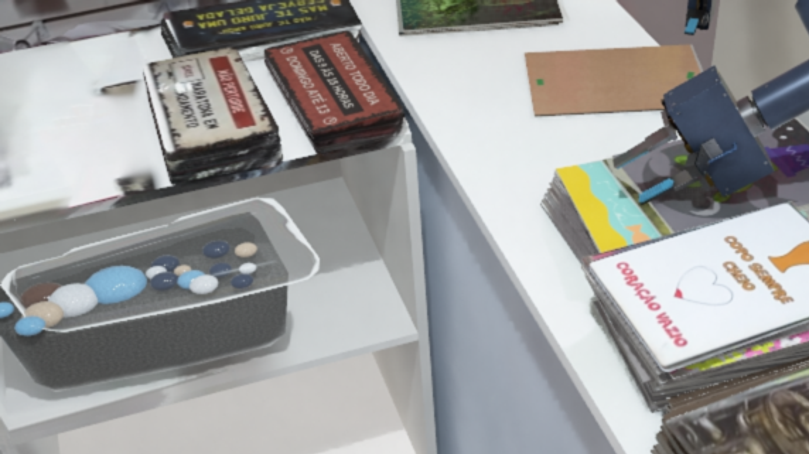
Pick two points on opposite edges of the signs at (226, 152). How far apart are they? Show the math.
Actual span ≈ 17.9 cm
Endpoints: (165, 159), (281, 146)
Span in the image = √((281 − 165)² + (159 − 146)²) = 117 px
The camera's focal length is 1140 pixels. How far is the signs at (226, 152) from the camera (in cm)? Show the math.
Distance = focal length × actual span / span in the image = 1140 × 17.9 / 117 = 174.4 cm
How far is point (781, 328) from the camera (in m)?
1.295
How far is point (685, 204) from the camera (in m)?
1.537
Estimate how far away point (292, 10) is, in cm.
212.5
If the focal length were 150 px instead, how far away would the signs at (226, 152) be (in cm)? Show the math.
Distance = focal length × actual span / span in the image = 150 × 17.9 / 117 = 22.9 cm
